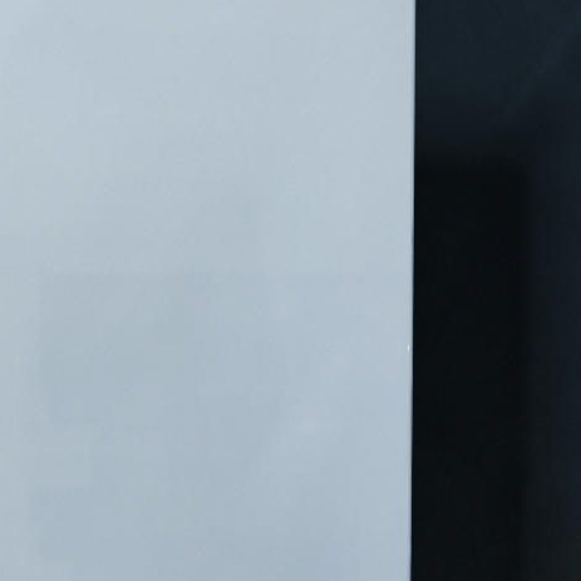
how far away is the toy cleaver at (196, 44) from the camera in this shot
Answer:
13.9 cm, roughly.
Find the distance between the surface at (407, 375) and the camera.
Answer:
13.9 cm.
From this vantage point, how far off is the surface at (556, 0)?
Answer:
Close to 19.1 cm.
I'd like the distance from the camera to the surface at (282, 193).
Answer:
Approximately 13.9 cm.
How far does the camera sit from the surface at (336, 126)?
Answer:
I'd estimate 13.9 cm.
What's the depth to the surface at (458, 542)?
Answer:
Roughly 19.0 cm from the viewpoint.
